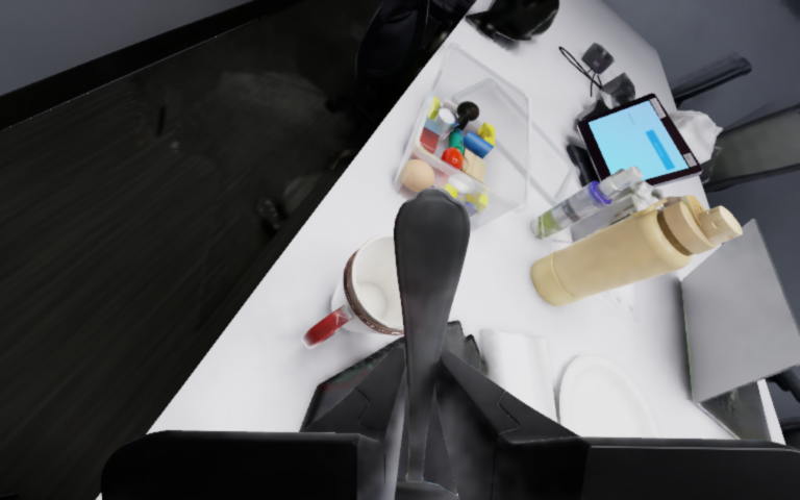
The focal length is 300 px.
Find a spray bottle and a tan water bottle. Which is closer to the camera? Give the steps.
Spray bottle: at (591, 196), depth ≈ 49.6 cm
Tan water bottle: at (620, 243), depth ≈ 41.1 cm
Depths: 41.1 < 49.6
Closer: tan water bottle
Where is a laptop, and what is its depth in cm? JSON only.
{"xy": [747, 297], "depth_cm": 55.7}
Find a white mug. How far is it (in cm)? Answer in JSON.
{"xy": [348, 318], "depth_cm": 27.3}
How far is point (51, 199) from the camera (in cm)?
91.1
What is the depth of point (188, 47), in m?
1.35
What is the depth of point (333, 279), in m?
0.38
